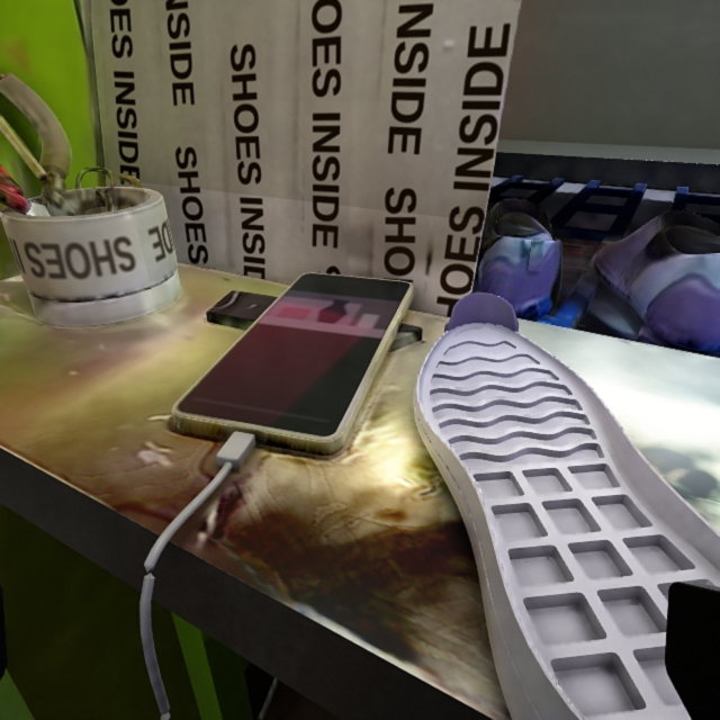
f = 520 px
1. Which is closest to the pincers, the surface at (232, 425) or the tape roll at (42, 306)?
the surface at (232, 425)
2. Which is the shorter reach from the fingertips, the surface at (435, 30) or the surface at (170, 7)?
the surface at (435, 30)
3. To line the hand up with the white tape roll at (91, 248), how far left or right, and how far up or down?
15.5 centimeters left, 8.4 centimeters up
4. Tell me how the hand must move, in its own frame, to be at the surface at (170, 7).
13.0 centimeters left, 26.0 centimeters up, 31.6 centimeters forward
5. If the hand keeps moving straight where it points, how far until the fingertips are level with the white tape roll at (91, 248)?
approx. 23.9 centimeters
